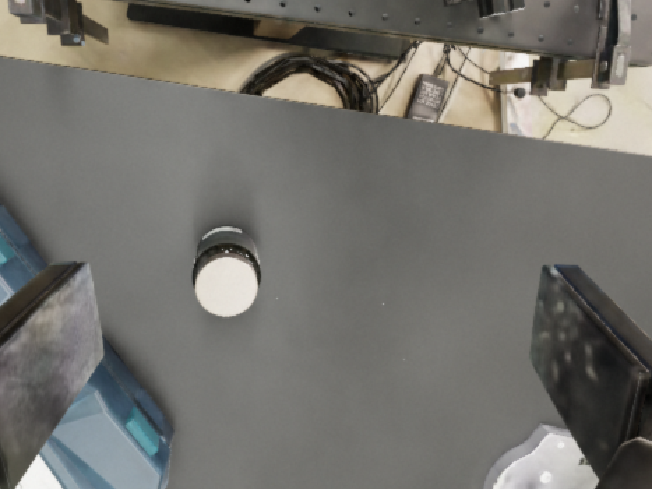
Estimate how far from the lens the spot at pixel 166,239 is. [mm] Digits only.
621
Figure out whether the spot at pixel 342,17 or the spot at pixel 27,450 is nearer the camera.
spot at pixel 27,450
Find the depth of the spot at pixel 557,391. [mm] Digits only.
103
The spot at pixel 105,164 closer than 750 millimetres to the lens?
yes
How far does the spot at pixel 326,263 lie from the point of view of this shot (mm)? Digits only.
655
